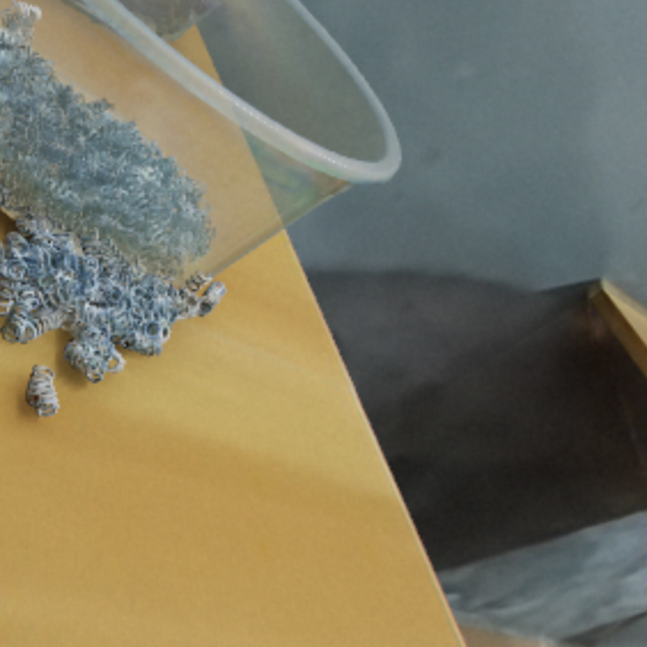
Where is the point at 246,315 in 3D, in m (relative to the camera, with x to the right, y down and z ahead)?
(-0.024, -0.001, 0.246)

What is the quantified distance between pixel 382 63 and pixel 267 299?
0.315 m

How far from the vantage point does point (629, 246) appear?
73.9cm

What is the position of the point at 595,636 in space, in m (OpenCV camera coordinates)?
(0.455, 0.545, 1.471)

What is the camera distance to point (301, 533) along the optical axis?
190 millimetres

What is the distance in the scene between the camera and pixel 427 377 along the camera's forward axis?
0.785 metres

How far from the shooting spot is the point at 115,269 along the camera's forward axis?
0.194 meters

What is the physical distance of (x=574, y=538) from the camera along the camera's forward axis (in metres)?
1.143

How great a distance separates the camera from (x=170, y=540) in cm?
15.6

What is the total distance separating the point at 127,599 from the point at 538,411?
0.788 meters

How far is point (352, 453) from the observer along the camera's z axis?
23.4cm

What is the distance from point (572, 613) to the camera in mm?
1359
